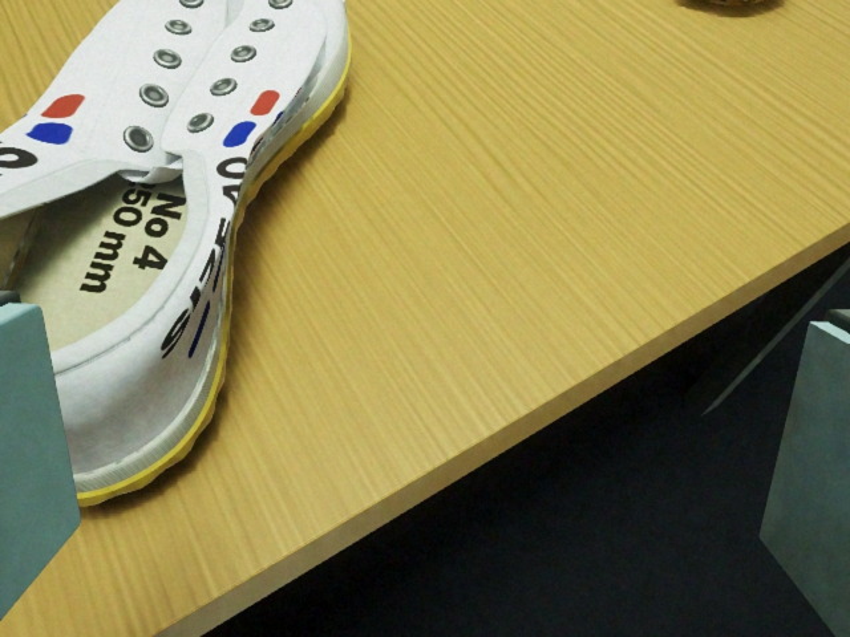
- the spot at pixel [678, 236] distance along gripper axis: 15 cm
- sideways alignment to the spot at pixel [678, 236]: 9 cm to the right
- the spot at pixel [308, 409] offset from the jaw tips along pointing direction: 10 cm
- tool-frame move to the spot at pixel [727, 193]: 11 cm to the right; 1 cm up; 17 cm forward
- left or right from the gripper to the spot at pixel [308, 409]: Left
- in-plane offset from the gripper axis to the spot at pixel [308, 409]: 3 cm to the left; 5 cm down
